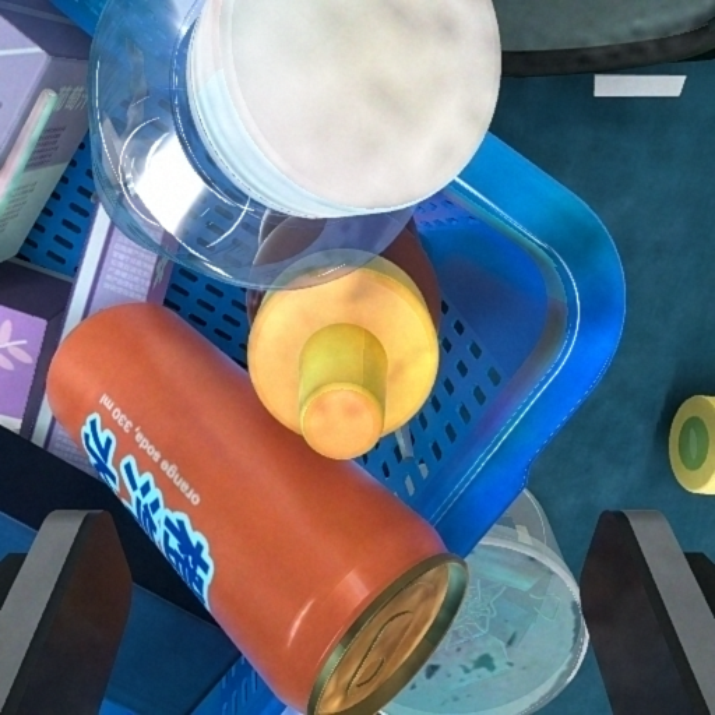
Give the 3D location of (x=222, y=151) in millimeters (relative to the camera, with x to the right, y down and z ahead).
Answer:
(-16, -24, 78)

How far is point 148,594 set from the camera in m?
0.221

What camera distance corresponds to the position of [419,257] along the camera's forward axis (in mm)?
165

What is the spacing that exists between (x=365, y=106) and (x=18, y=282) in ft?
0.710

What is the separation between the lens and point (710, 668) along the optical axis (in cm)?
7.1

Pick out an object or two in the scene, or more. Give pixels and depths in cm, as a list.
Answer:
- orange can (267, 573): 15.3 cm

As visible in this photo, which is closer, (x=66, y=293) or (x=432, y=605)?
(x=432, y=605)

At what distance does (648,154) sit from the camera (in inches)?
10.13

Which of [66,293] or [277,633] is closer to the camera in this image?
[277,633]

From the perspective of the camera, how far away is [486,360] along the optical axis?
203 mm

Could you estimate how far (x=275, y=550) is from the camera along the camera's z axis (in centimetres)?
15.5

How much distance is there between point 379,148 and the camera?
2.82 inches

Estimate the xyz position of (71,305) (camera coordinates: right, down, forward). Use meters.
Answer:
(-0.102, -0.019, 0.238)

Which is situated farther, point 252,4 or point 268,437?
point 268,437

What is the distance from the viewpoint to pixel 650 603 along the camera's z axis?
78mm

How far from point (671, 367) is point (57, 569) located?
272mm

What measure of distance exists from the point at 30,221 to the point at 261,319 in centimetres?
16.3

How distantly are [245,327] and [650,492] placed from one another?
203 millimetres
